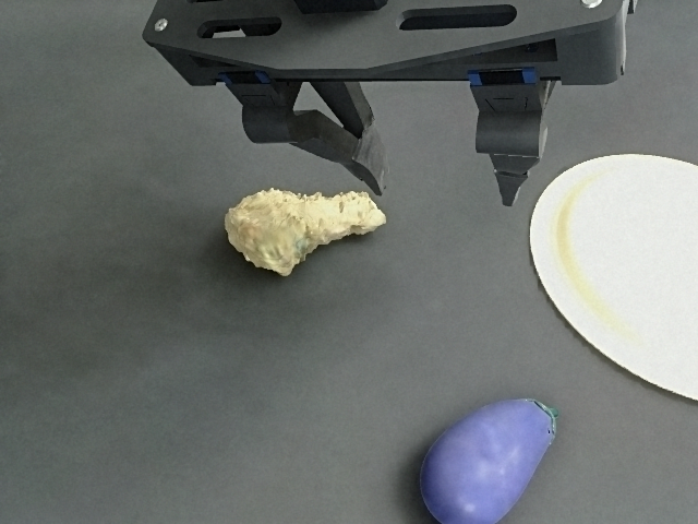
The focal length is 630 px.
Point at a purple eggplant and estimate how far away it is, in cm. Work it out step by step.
Location: (490, 445)
Endpoints: (443, 433), (527, 482)
Span in pixels = √((527 - 443)² + (482 - 433)²) = 97 px
Actual span ≈ 3.7 cm
Depth = focal length × actual span / span in pixels = 630 × 3.7 / 97 = 24.0 cm
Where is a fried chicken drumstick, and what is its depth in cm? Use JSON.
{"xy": [271, 231], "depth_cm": 31.4}
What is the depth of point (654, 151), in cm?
42.7
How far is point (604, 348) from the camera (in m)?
0.321
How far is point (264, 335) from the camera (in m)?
0.314
